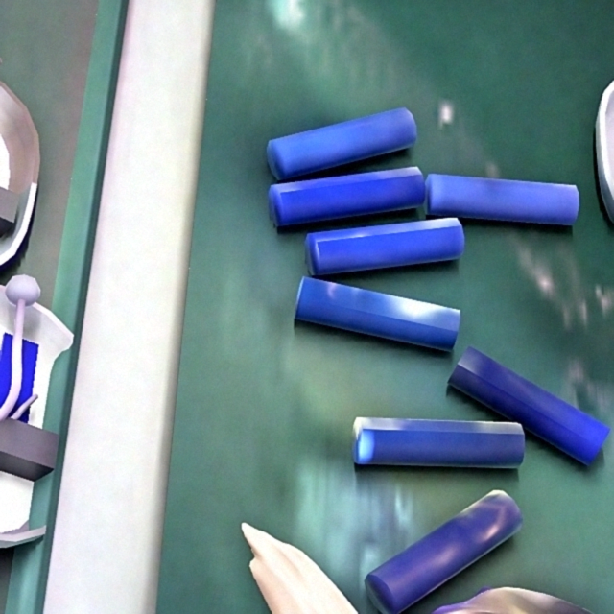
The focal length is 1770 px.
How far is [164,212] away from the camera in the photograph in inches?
28.62

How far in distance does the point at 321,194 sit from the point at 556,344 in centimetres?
11.5

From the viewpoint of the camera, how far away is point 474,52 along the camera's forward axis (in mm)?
819

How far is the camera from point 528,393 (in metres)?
0.692

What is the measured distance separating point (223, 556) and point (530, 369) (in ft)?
0.518

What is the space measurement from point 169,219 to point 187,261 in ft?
0.072

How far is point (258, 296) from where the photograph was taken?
0.714 meters

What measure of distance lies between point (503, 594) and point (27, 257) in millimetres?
244

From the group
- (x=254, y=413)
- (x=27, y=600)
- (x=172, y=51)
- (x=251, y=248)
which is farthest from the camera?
(x=172, y=51)

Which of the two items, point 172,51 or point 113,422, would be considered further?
point 172,51

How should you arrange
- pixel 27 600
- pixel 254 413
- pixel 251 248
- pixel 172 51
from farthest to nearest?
pixel 172 51 > pixel 251 248 > pixel 254 413 > pixel 27 600

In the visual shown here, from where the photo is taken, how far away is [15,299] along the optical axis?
2.215 feet

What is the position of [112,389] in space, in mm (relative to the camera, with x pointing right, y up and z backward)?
(-74, -32, -673)

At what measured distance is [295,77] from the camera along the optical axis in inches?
31.00

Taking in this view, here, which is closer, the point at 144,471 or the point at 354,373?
the point at 144,471

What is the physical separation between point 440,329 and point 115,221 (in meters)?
0.139

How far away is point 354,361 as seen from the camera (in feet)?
2.316

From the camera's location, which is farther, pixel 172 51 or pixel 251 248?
pixel 172 51

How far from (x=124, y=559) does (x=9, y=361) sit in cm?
10.0

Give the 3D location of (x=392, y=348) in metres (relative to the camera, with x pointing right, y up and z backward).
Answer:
(0.035, -0.017, -0.713)

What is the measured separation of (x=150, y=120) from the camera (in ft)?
2.472

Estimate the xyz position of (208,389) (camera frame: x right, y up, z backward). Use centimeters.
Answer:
(-3.8, -3.2, -68.4)

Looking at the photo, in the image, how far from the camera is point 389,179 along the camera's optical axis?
740mm
